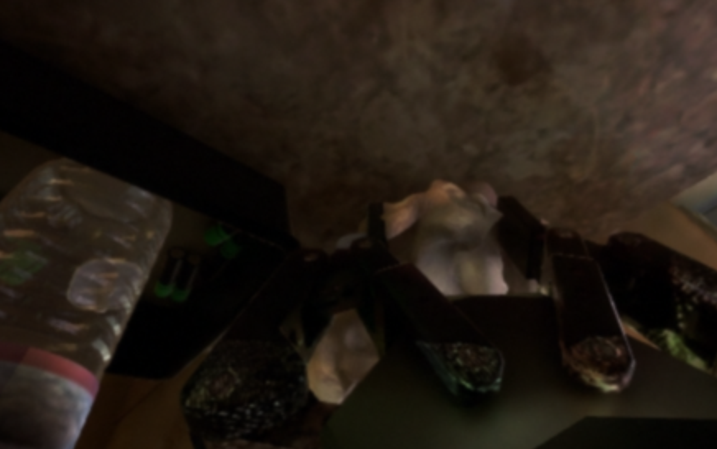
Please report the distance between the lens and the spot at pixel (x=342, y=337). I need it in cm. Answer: 16.4 centimetres
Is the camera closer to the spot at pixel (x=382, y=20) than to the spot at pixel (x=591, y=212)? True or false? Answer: true
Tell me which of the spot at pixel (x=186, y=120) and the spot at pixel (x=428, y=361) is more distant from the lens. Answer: the spot at pixel (x=186, y=120)
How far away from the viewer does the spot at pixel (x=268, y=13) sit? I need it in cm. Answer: 13.5 centimetres
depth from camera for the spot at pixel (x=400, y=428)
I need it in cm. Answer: 6.4 centimetres
